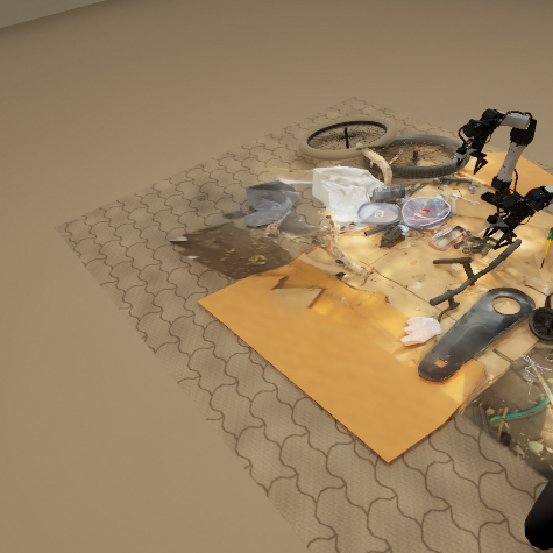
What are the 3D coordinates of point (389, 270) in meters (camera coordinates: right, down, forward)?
(0.531, -0.027, 2.387)

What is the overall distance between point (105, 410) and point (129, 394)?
0.352ft

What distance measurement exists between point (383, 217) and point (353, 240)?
228 mm

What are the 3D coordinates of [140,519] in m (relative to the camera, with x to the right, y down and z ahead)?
(-0.438, 0.783, 1.626)

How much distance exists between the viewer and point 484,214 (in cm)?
263.1

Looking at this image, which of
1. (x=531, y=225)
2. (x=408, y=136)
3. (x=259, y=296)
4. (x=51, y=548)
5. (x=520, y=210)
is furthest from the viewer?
(x=408, y=136)

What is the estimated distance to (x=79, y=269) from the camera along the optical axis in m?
2.684

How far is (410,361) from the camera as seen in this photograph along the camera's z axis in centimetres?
195.9

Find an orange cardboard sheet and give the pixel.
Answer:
(370, 377)

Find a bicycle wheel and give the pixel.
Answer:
(418, 139)

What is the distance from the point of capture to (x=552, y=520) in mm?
1144

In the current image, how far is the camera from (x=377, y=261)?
2448 mm

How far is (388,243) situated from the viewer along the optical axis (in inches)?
98.44

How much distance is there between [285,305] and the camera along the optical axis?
7.470 feet

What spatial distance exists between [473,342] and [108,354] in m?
1.511

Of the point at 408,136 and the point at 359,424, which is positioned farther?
the point at 408,136

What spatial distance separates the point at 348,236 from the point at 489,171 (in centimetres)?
98.6

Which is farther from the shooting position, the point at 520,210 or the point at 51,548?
the point at 520,210

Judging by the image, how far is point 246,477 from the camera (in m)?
1.692

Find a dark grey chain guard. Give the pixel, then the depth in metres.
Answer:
[452,346], 1.981 metres
